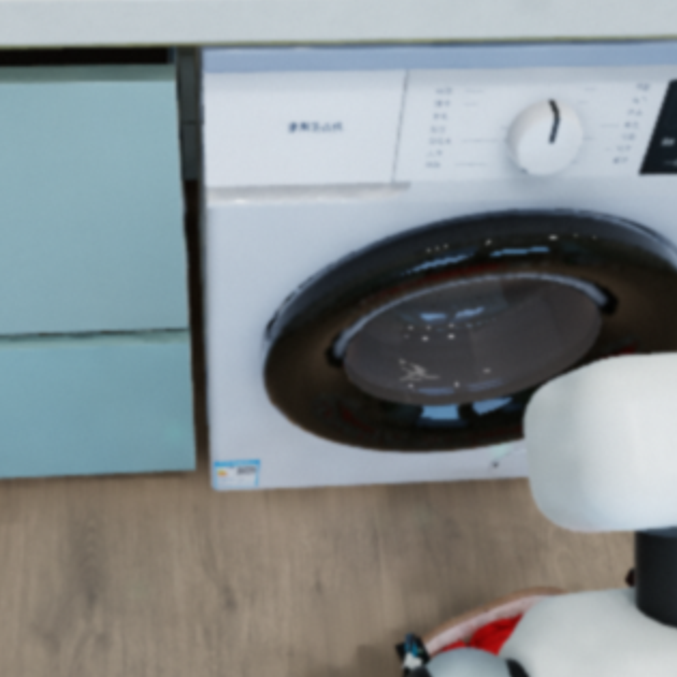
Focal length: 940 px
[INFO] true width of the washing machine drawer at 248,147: 10 centimeters.
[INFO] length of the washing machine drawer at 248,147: 16 centimeters.
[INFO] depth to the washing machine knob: 77 centimeters.
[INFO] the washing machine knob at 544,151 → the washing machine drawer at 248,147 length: 24 centimeters.
